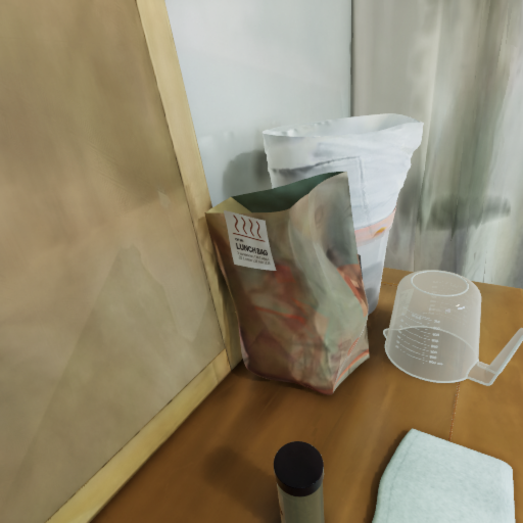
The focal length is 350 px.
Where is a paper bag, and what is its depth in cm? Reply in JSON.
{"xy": [265, 243], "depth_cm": 41.2}
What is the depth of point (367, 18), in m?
1.030
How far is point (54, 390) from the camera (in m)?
0.327
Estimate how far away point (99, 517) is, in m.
0.371
